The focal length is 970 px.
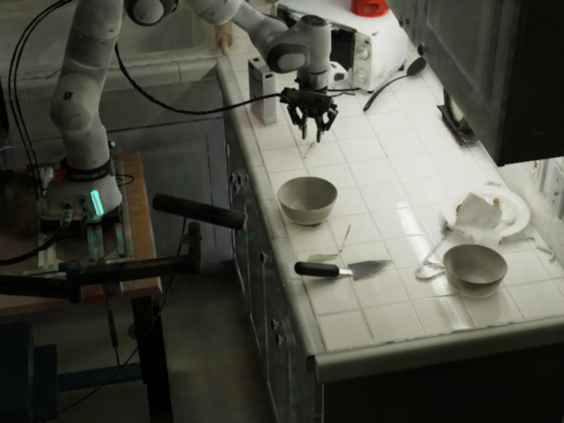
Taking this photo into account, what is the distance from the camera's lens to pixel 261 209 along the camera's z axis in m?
2.417

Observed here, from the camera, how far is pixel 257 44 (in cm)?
246.2

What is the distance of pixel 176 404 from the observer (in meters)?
3.126

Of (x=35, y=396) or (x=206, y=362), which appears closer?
(x=35, y=396)

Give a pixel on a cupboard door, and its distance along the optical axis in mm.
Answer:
(474, 67), 1738 mm

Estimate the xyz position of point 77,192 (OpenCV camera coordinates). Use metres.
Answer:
(-0.526, -0.048, 2.488)

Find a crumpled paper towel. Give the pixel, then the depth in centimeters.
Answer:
(478, 215), 228.1 centimeters

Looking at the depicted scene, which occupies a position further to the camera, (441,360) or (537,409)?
(537,409)

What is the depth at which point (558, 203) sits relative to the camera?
7.095 ft

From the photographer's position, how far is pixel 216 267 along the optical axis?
3.637 meters

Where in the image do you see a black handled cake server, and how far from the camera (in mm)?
[316,269], 2156 mm

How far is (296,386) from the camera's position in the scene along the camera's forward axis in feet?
7.701

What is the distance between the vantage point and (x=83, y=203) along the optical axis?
250.8 cm

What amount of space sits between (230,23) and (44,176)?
0.819m

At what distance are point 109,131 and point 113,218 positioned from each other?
0.640 m

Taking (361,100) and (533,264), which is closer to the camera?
(533,264)

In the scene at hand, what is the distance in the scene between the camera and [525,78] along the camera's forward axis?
5.268 feet

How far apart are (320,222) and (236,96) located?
0.668 metres

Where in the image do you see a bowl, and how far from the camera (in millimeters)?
[480, 264], 2189 millimeters

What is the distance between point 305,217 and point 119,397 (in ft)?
3.911

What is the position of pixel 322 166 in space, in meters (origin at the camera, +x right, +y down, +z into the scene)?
(0.105, -0.119, 2.551)
